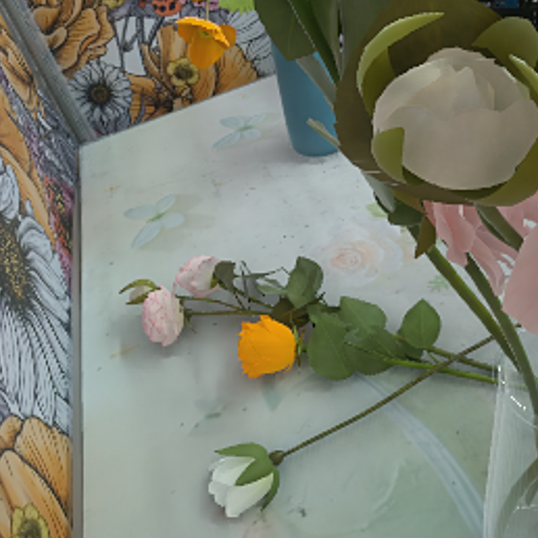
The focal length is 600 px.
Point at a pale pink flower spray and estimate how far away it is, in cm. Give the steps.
Position in the image: (305, 272)
Edges: (141, 305), (322, 282)
Span in the image = sqrt((322 - 141)^2 + (305 - 282)^2) = 182 px
True span: about 19.4 cm
Distance from the camera = focal length * true span / span in the image = 600 * 19.4 / 182 = 64.0 cm
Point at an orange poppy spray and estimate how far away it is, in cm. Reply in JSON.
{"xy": [211, 34], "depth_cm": 54.1}
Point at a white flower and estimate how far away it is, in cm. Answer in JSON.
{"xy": [238, 470], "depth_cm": 48.3}
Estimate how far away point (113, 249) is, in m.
0.828
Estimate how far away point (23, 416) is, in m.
0.540
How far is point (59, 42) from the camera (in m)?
1.084
